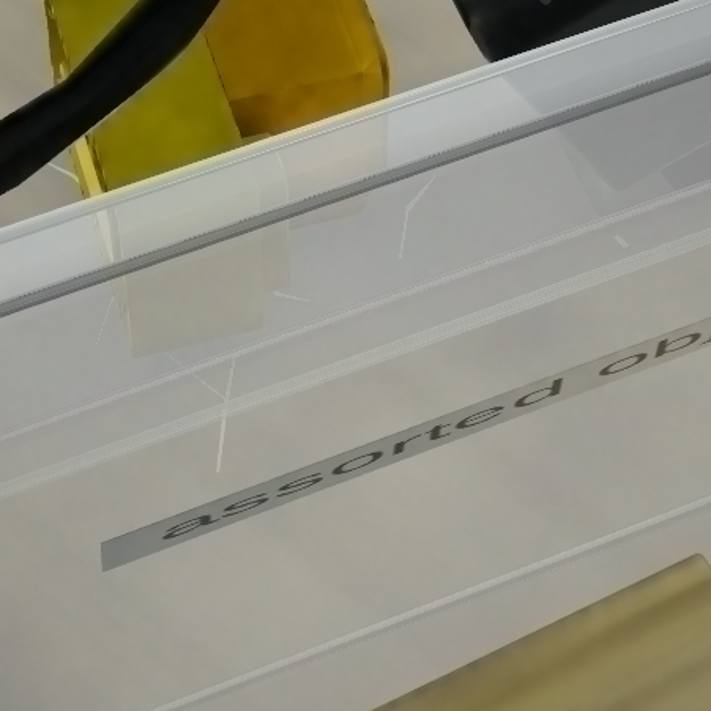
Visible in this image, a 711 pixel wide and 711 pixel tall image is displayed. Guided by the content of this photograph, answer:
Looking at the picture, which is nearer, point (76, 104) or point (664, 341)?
point (76, 104)

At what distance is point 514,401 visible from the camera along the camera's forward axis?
27.5 cm

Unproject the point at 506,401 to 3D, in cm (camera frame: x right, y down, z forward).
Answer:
(1.5, 0.5, 27.4)

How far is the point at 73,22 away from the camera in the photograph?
379mm

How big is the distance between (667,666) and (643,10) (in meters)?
0.07

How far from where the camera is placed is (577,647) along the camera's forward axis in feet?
0.89

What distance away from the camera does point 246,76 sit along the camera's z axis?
0.37 metres

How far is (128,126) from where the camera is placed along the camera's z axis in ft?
1.21

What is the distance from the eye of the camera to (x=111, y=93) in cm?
21.1

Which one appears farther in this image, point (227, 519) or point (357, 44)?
point (357, 44)

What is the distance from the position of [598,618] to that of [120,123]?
126 mm

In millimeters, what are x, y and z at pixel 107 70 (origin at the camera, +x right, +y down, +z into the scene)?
(-19, -22, 210)

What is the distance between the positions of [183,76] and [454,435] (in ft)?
0.37

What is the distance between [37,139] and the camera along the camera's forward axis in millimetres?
210

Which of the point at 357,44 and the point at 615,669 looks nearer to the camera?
the point at 615,669

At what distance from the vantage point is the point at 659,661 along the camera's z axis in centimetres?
27.0

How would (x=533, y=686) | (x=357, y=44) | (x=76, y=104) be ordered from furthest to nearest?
(x=357, y=44) > (x=533, y=686) > (x=76, y=104)

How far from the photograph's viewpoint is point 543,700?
10.51 inches

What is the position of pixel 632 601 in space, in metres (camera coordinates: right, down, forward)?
(0.028, 0.025, 0.273)

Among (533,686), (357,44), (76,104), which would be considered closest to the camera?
(76,104)
